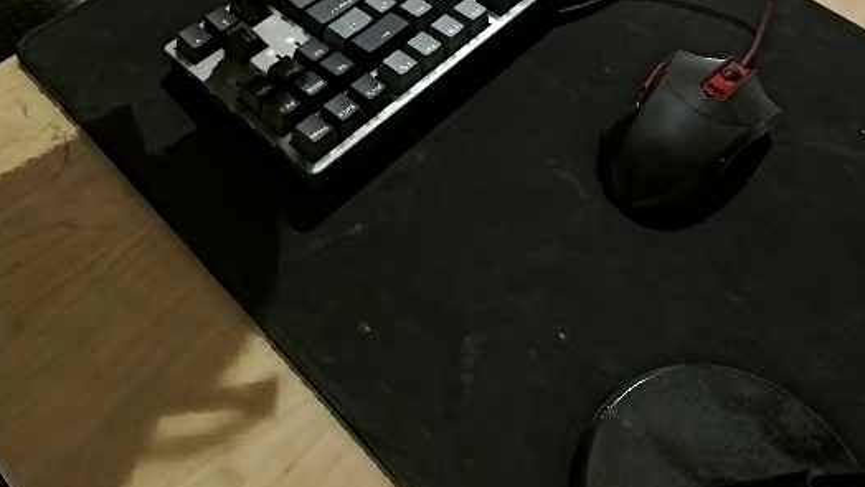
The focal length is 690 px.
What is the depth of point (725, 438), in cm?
28.4
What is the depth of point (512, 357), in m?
0.322
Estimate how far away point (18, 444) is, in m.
0.300
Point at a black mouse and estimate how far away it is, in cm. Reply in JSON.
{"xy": [667, 127], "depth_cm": 35.0}
